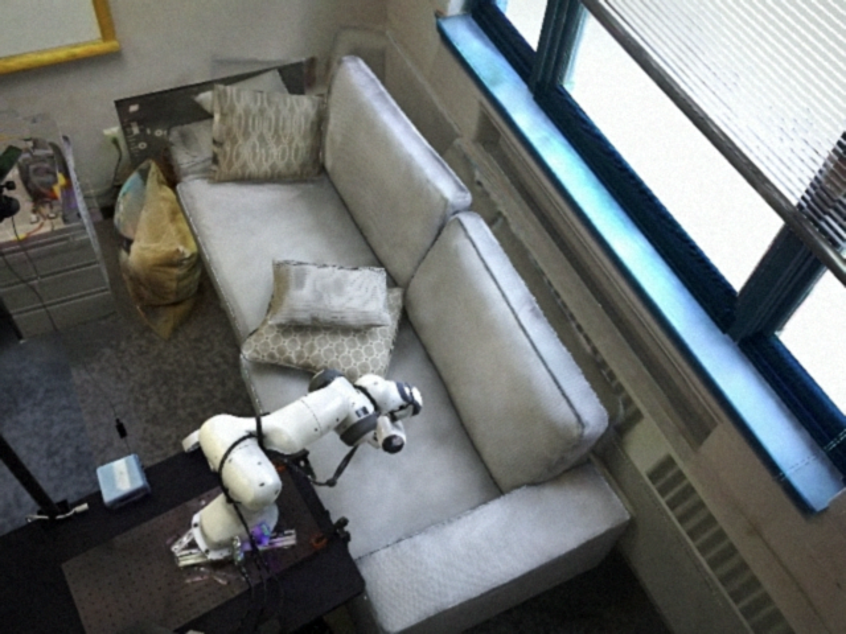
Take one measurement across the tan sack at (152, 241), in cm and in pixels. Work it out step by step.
Physical size ≈ 66.4 cm
Endpoints: (128, 177), (182, 321)
Size in pixels = √((182 - 128)² + (321 - 177)²) = 154 px
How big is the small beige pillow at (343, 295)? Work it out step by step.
Physical size ≈ 39.4 cm
Endpoints: (273, 290), (387, 299)
Size in pixels = √((387 - 273)² + (299 - 290)²) = 114 px
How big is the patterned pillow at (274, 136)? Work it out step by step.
Physical size ≈ 43.5 cm
Endpoints: (213, 133), (321, 140)
Size in pixels = √((321 - 213)² + (140 - 133)²) = 108 px
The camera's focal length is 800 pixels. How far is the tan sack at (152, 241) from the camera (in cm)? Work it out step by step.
Depth = focal length · physical size / size in pixels = 800 · 66.4 / 154 = 344.9 cm
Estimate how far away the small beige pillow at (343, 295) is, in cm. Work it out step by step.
Depth = focal length · physical size / size in pixels = 800 · 39.4 / 114 = 276.5 cm
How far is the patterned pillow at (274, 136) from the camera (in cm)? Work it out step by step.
Depth = focal length · physical size / size in pixels = 800 · 43.5 / 108 = 322.2 cm
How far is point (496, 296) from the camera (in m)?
2.651
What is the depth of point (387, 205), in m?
3.042
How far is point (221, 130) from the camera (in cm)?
320.3
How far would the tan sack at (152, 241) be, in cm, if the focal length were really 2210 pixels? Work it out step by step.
Depth = focal length · physical size / size in pixels = 2210 · 66.4 / 154 = 952.9 cm
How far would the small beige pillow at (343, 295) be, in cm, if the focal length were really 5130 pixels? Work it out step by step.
Depth = focal length · physical size / size in pixels = 5130 · 39.4 / 114 = 1773.0 cm
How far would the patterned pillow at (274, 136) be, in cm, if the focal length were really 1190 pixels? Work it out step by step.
Depth = focal length · physical size / size in pixels = 1190 · 43.5 / 108 = 479.3 cm
